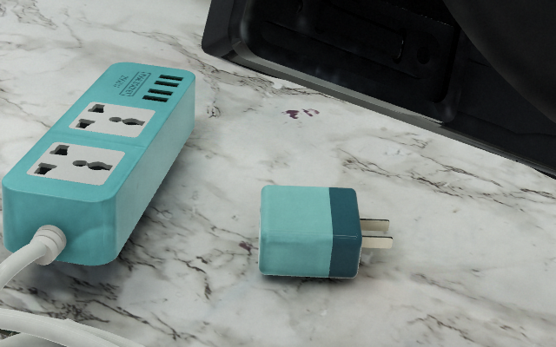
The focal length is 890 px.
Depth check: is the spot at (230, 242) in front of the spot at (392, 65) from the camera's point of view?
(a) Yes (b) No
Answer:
(b) No
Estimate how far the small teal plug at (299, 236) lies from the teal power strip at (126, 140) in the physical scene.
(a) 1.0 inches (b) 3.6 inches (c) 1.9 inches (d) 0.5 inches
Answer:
(b) 3.6 inches
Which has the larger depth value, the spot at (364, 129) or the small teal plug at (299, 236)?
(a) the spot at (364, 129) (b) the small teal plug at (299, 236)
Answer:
(a) the spot at (364, 129)
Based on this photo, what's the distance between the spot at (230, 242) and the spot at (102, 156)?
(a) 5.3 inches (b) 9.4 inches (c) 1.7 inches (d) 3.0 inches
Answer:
(d) 3.0 inches
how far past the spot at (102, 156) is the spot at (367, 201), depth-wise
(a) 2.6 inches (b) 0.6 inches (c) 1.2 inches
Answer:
(a) 2.6 inches
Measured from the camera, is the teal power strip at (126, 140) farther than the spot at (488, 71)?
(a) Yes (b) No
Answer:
(a) Yes
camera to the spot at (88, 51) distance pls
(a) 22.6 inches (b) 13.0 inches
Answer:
(a) 22.6 inches
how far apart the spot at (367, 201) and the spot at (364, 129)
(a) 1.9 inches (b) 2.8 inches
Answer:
(b) 2.8 inches
